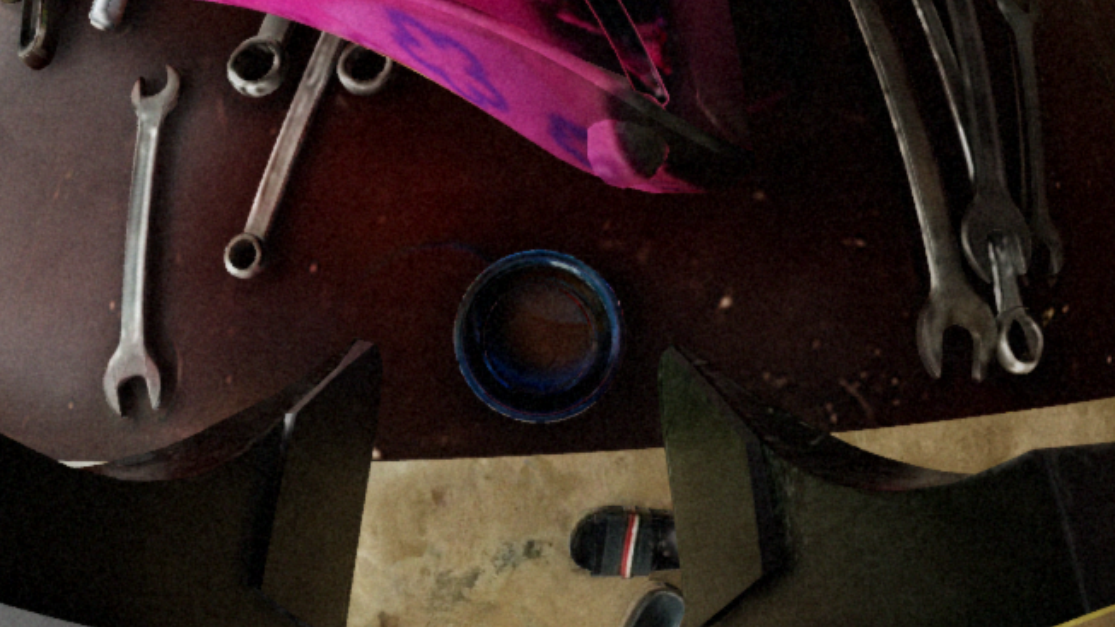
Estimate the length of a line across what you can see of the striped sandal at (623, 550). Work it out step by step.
Physical span ≈ 10.8 cm
Edge pixels: (623, 505), (623, 579)
Span in pixels = 579 − 505 = 74 px
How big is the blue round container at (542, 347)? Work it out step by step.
Physical span ≈ 4.3 cm
Edge pixels: (540, 249), (540, 421)
Span in pixels = 421 − 249 = 172 px
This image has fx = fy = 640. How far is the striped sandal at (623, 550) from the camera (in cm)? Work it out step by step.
Depth = focal length × physical span / span in pixels = 640 × 10.8 / 74 = 93.4 cm
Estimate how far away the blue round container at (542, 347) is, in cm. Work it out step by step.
Depth = focal length × physical span / span in pixels = 640 × 4.3 / 172 = 16.0 cm
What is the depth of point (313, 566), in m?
0.10
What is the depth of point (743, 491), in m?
0.09
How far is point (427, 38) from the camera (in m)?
0.10
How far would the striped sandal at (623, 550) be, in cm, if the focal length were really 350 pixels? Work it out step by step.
Depth = focal length × physical span / span in pixels = 350 × 10.8 / 74 = 51.1 cm
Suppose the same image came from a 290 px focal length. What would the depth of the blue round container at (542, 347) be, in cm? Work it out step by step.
Depth = focal length × physical span / span in pixels = 290 × 4.3 / 172 = 7.2 cm
